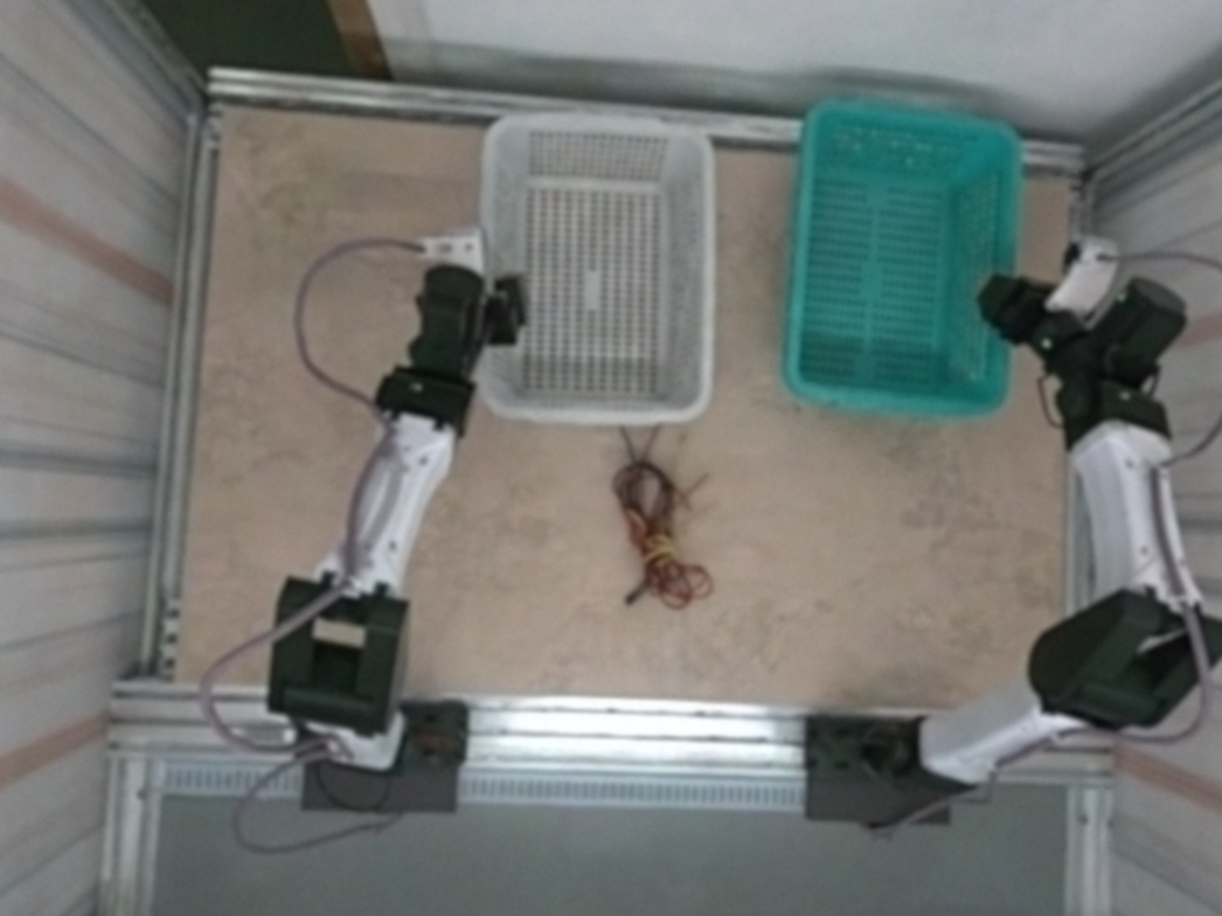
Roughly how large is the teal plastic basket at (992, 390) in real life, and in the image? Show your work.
Actual size: about 35.8 cm
Opposite edges: (894, 410), (917, 108)
Size in the image = sqrt((917 - 894)^2 + (410 - 108)^2) = 303 px
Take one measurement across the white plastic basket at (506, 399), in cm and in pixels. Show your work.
Actual size: about 35.8 cm
Opposite edges: (595, 424), (598, 115)
Size in the image = sqrt((598 - 595)^2 + (424 - 115)^2) = 309 px
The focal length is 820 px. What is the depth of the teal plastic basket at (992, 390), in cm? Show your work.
Distance = focal length * actual size / size in the image = 820 * 35.8 / 303 = 96.9 cm
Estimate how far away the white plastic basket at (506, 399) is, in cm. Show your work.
Distance = focal length * actual size / size in the image = 820 * 35.8 / 309 = 95.0 cm
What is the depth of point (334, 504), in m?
1.001
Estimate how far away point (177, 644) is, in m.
0.977
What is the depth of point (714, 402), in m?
1.046
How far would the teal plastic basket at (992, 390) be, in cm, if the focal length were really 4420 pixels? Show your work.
Distance = focal length * actual size / size in the image = 4420 * 35.8 / 303 = 522.2 cm
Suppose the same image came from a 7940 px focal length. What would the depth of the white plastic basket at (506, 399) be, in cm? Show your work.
Distance = focal length * actual size / size in the image = 7940 * 35.8 / 309 = 919.9 cm
